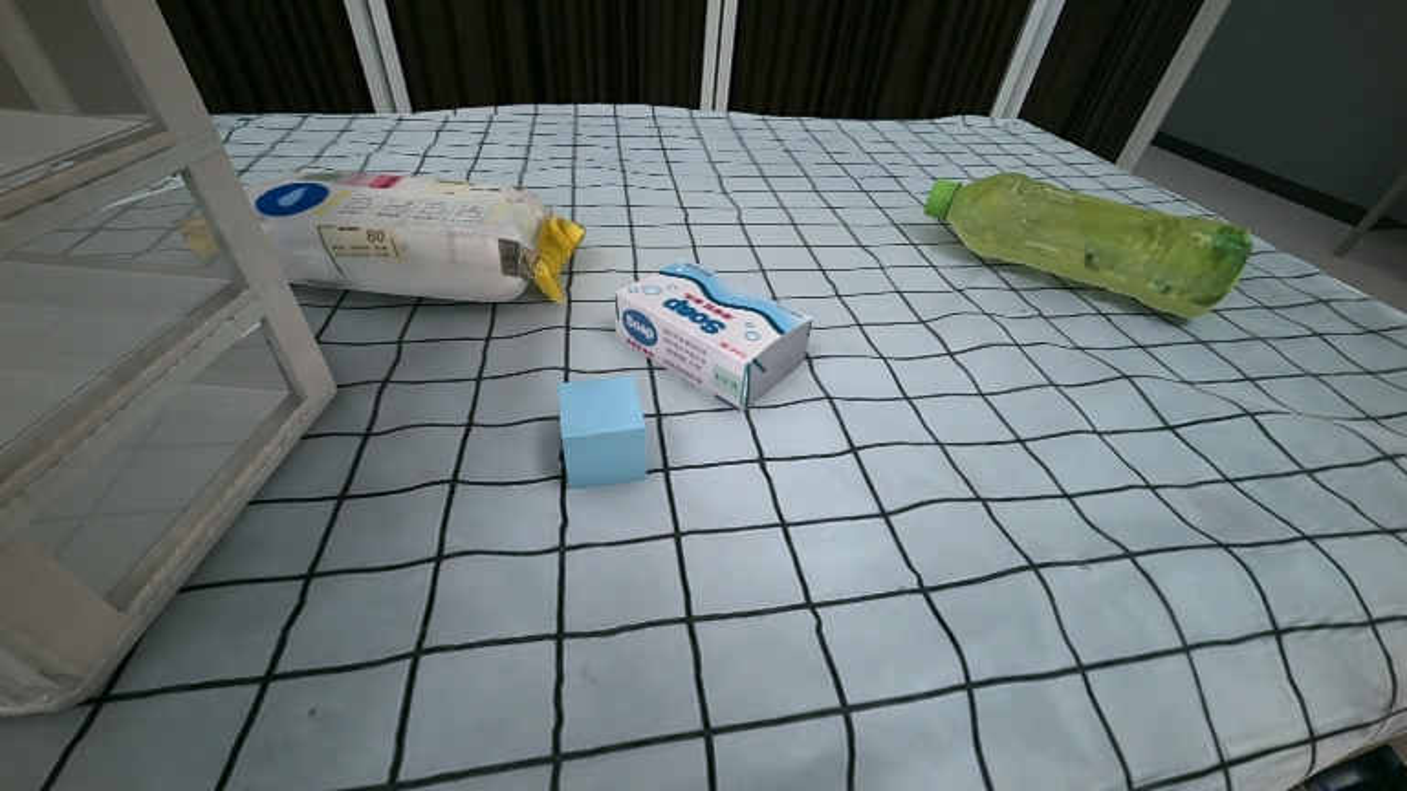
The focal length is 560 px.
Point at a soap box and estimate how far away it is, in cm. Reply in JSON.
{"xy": [665, 323], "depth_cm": 30.5}
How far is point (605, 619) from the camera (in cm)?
20.7
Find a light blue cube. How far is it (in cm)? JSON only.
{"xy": [616, 453], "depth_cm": 24.4}
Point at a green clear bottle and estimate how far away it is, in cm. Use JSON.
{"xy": [1017, 226], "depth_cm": 41.9}
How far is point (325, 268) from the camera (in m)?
0.34
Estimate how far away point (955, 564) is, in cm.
23.3
